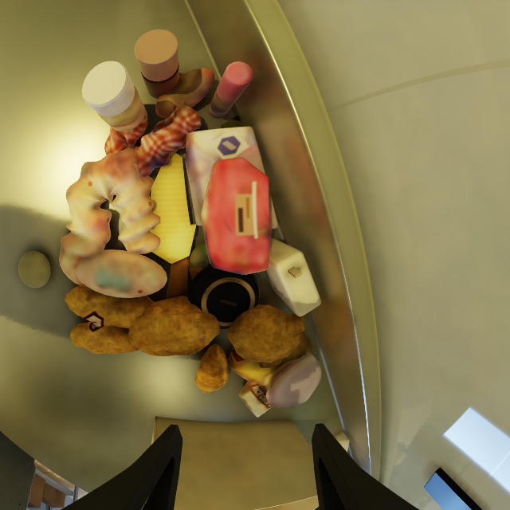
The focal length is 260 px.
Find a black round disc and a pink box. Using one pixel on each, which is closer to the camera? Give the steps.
Black round disc: pixel (214, 287), depth ≈ 22.0 cm
Pink box: pixel (249, 234), depth ≈ 19.0 cm
Depths: 19.0 < 22.0
Answer: pink box
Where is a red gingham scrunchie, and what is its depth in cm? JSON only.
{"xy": [151, 158], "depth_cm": 17.7}
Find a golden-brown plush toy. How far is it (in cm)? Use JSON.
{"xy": [170, 325], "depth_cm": 20.1}
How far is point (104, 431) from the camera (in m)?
0.263
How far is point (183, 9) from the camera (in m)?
0.157
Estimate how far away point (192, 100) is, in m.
0.175
